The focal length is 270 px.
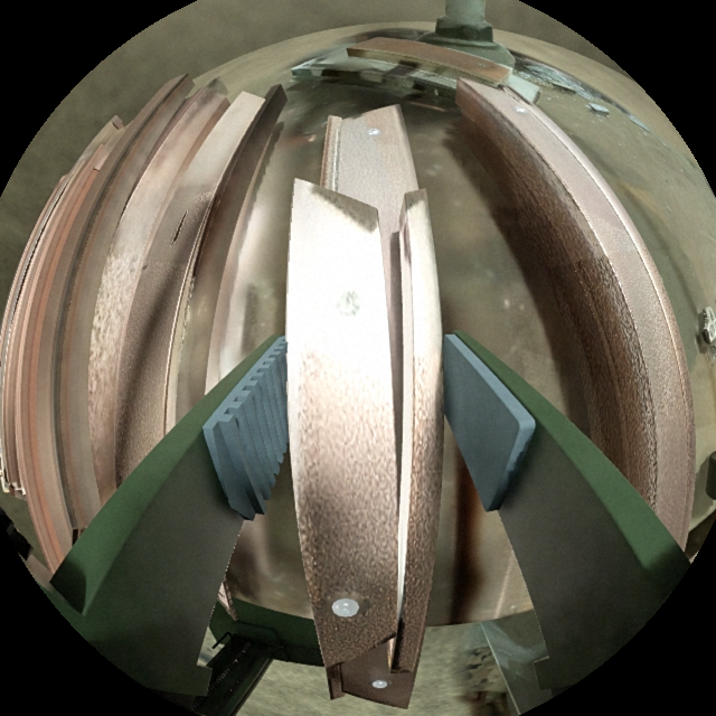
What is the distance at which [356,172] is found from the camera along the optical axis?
11.9 cm

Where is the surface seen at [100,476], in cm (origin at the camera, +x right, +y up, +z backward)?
(-13.0, -5.9, -8.2)

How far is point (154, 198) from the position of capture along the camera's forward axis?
4.49 inches

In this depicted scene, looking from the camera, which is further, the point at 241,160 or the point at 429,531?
the point at 241,160

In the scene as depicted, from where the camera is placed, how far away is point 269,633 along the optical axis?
1.666 ft

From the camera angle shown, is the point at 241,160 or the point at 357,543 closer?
the point at 357,543

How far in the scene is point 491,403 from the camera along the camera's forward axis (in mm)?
46

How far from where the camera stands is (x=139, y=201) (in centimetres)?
10.3

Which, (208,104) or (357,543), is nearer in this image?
(357,543)

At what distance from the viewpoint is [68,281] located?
0.064m

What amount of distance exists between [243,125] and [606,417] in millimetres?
273

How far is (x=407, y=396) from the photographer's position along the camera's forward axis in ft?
0.279

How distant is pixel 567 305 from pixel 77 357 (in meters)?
0.228

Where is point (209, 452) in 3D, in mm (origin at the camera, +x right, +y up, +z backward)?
(-23, -15, -37)

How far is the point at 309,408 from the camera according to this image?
70mm

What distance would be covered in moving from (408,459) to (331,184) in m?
0.137

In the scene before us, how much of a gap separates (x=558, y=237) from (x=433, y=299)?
8.5 cm
